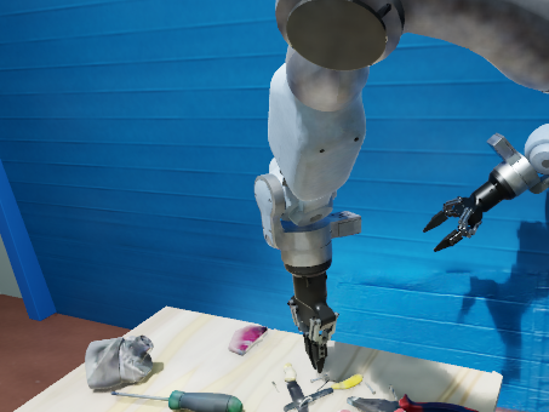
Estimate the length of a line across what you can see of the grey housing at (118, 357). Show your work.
Actual size: about 7.3 cm
Edge pixels: (116, 338), (122, 381)
Size in the image = sqrt((122 - 116)^2 + (381 - 338)^2) = 43 px
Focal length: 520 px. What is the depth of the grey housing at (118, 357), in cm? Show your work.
Depth = focal length * actual size / size in the image = 520 * 7.3 / 43 = 88.3 cm
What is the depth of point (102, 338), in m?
1.989
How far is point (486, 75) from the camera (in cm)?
110.7
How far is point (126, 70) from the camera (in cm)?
149.7
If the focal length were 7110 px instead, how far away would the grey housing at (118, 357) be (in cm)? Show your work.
Depth = focal length * actual size / size in the image = 7110 * 7.3 / 43 = 1207.0 cm
